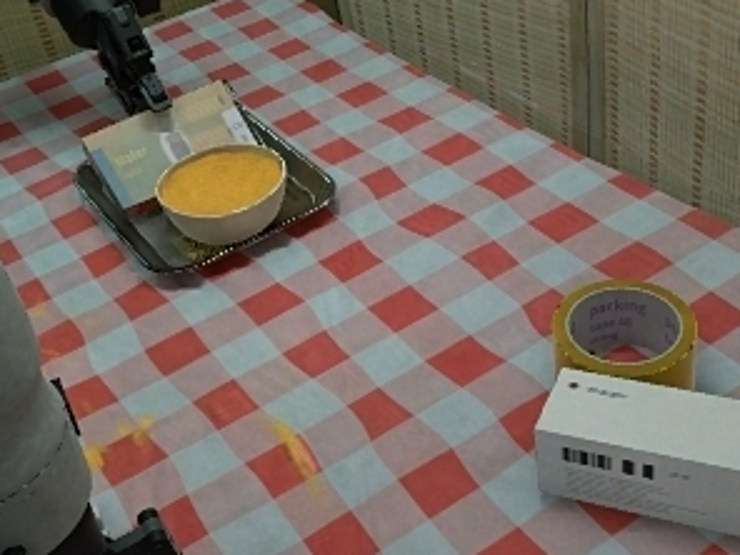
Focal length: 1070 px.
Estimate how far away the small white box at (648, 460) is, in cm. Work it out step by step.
Real span ≈ 8.4 cm
Edges: (638, 512), (663, 385)
Apparent span = sqrt((663 - 638)^2 + (512 - 385)^2) = 129 px
Distance from the camera = focal length * real span / apparent span = 1070 * 8.4 / 129 = 69.7 cm
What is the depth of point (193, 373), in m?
0.859
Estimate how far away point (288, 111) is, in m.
1.188
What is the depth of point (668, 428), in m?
0.679
